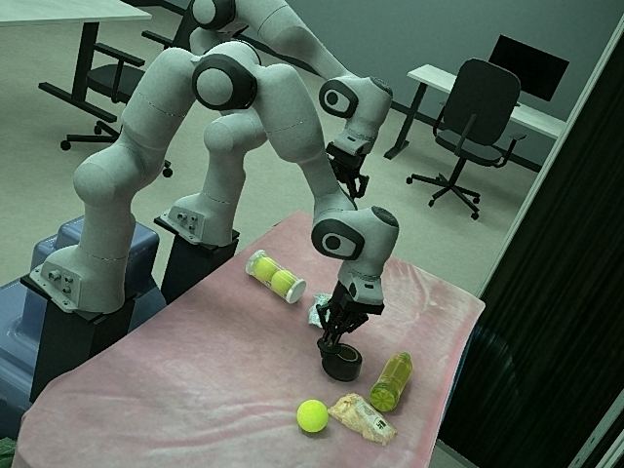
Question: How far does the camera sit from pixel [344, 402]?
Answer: 1.49m

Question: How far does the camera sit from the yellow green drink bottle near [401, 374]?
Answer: 1.58m

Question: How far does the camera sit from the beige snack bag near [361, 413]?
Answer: 1.47m

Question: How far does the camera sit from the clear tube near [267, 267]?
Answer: 1.81m

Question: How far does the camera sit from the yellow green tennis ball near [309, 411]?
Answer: 1.37m

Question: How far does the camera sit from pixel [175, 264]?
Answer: 1.98m

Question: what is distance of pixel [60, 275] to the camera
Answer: 1.49m

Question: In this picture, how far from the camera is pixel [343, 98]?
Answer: 1.63m

